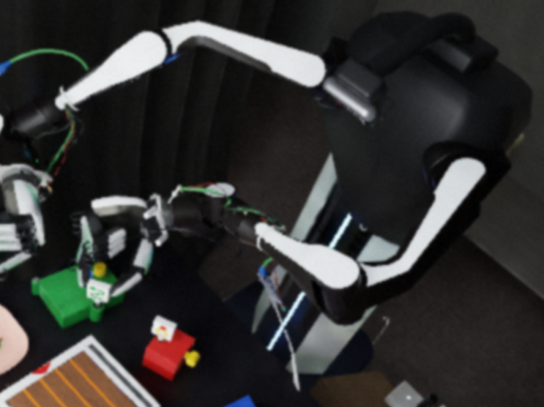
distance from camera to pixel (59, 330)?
Approx. 80.1 cm
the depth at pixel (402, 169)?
Approx. 86.6 cm
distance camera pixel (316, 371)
Approx. 144.9 cm
